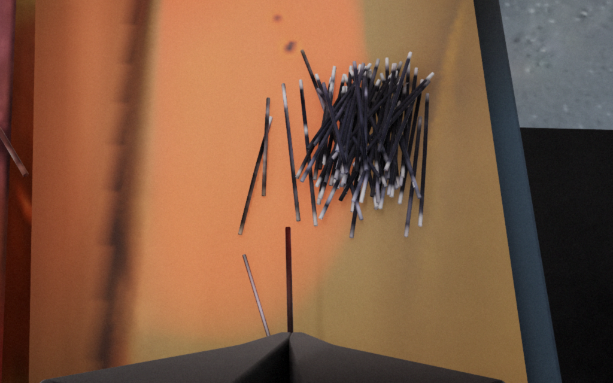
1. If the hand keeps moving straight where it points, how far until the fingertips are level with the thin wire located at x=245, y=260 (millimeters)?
54
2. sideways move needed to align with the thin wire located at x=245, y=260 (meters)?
0.016 left
